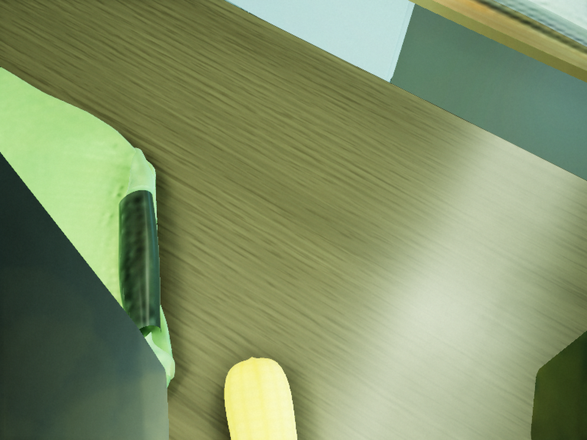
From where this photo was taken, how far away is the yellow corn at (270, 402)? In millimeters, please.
159 millimeters

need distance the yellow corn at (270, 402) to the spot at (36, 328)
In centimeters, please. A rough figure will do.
12 centimeters

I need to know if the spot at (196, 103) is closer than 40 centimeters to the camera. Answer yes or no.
yes

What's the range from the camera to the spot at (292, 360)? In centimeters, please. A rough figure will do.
18 centimeters

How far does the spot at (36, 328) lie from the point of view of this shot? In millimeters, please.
48 millimeters

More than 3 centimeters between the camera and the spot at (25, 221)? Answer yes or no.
yes

